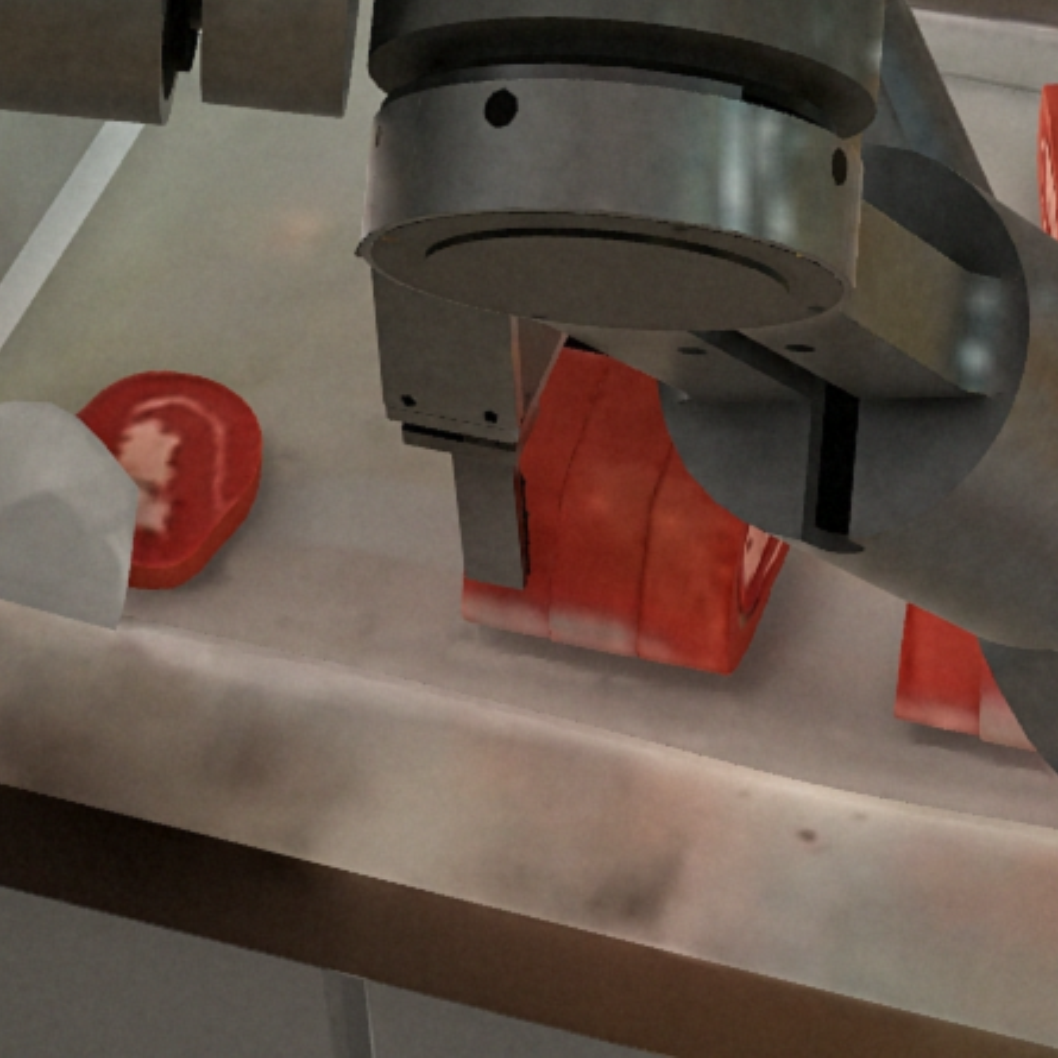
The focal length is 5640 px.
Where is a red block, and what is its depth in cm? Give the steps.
Pixel: (602, 471)
Edges: (561, 499), (651, 513)
Span in the image = √((651 − 561)² + (513 − 499)²) = 91 px
Actual span ≈ 3.0 cm
Distance from the camera = focal length × actual span / span in the image = 5640 × 3.0 / 91 = 185.9 cm
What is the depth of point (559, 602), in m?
1.837
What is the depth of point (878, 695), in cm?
184.7
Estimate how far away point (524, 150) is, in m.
1.184
